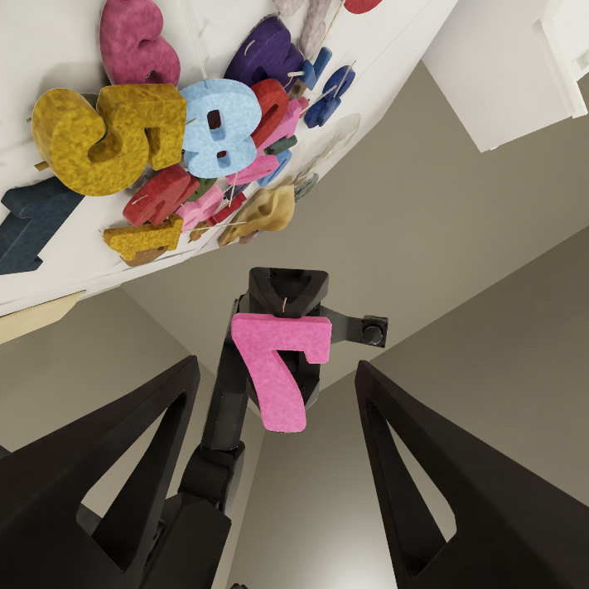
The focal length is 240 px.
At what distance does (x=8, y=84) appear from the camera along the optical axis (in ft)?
0.281

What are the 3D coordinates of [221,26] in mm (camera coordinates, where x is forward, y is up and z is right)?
(134, 149, -42)

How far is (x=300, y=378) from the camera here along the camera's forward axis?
0.217 meters

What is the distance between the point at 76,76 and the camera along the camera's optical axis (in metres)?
0.100

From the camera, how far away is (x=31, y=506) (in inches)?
1.45

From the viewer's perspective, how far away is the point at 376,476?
8.5 centimetres

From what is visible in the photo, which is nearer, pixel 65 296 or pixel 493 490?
pixel 493 490

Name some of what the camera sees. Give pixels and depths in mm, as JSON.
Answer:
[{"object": "gold number candle", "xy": [134, 106], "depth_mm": 106}, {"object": "tan cloth", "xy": [278, 203], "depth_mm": 542}, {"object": "light blue number candle", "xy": [242, 101], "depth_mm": 150}, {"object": "bright pink number", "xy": [271, 333], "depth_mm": 135}, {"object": "small magenta number candle", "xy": [138, 29], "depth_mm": 96}, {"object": "clear plastic bag", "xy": [323, 140], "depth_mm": 471}]

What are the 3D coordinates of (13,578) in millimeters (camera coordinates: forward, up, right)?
(35, -45, -44)

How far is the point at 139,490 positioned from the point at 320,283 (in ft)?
0.483

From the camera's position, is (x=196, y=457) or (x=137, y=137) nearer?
(x=137, y=137)

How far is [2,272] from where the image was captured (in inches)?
5.29

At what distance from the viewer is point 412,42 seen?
454mm

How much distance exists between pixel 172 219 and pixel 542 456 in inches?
80.02

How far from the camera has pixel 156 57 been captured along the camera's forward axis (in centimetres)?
11.0

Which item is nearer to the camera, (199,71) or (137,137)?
(137,137)

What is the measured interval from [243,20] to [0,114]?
0.443 feet
